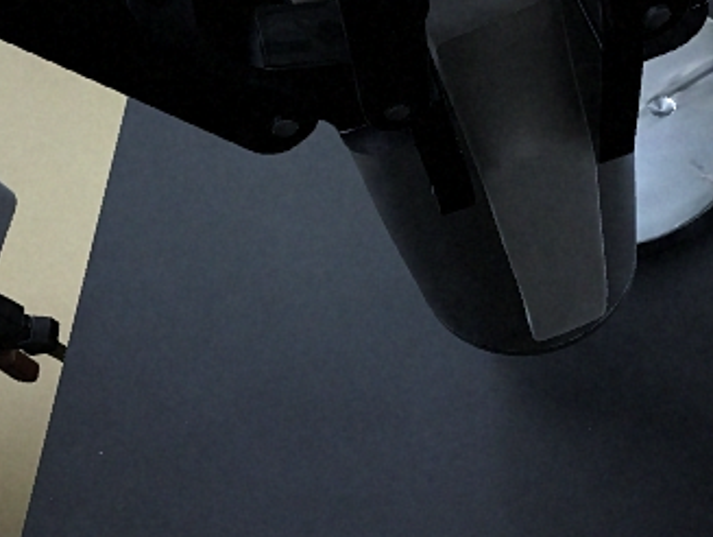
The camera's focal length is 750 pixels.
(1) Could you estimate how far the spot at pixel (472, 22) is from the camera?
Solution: By my estimate, the spot at pixel (472, 22) is 5.5 inches from the camera.
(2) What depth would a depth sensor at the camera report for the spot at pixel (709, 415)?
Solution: By my estimate, the spot at pixel (709, 415) is 14.4 inches from the camera.
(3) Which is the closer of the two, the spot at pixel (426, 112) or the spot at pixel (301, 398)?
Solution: In the depth comparison of the spot at pixel (426, 112) and the spot at pixel (301, 398), the closer one is the spot at pixel (426, 112).
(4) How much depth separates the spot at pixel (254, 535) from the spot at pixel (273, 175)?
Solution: With the spot at pixel (254, 535) set to zero depth, the spot at pixel (273, 175) sits at 4.0 inches.
